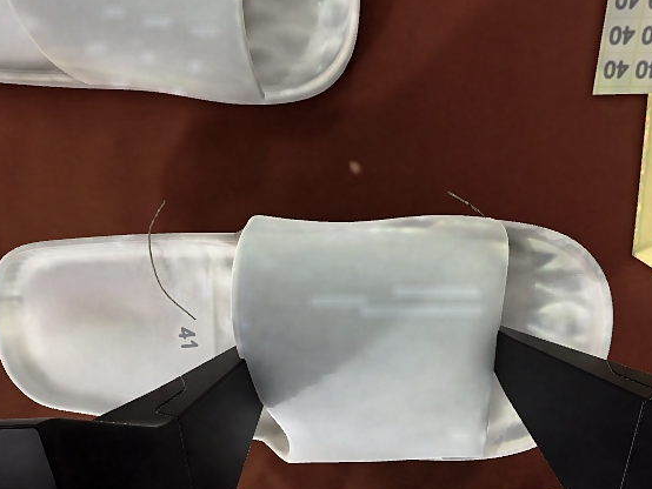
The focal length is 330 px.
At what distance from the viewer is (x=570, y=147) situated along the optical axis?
6.05 inches

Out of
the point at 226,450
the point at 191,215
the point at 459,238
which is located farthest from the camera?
the point at 191,215

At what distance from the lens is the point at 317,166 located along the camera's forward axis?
17.3 cm

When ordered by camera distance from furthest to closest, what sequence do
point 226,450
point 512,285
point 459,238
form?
point 512,285
point 459,238
point 226,450

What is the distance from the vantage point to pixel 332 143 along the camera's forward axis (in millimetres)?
171

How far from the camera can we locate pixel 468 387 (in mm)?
97

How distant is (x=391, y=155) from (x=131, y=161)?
5.45 inches

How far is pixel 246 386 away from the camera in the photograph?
0.082 metres

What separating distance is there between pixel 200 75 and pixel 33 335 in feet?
0.433

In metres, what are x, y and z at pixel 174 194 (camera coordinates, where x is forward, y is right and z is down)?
(0.186, -0.080, -0.026)

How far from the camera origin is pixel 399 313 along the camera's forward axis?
88mm

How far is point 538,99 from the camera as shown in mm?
154

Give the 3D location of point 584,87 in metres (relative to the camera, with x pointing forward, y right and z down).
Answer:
(0.151, 0.122, -0.073)

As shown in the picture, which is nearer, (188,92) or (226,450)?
(226,450)

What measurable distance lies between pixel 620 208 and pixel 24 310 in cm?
27.8

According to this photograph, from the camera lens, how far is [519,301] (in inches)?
4.62

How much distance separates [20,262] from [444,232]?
0.547 feet

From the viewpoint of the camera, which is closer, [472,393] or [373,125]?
[472,393]

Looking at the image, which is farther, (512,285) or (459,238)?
(512,285)

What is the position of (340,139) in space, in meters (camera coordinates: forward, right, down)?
(0.170, 0.009, -0.052)

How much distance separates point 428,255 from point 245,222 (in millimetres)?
116

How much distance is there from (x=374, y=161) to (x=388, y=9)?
6.8 cm

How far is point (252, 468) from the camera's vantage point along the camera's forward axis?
0.648 ft
